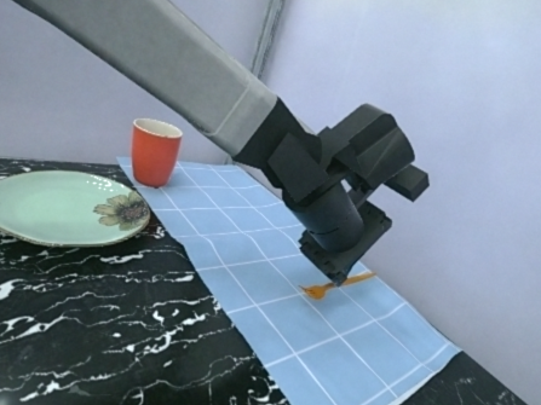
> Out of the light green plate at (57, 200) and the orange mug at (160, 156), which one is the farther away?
the orange mug
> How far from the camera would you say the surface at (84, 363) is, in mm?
approximately 280 millimeters
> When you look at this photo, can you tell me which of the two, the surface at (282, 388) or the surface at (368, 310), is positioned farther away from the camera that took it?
the surface at (368, 310)
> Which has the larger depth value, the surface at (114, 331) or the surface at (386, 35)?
the surface at (386, 35)
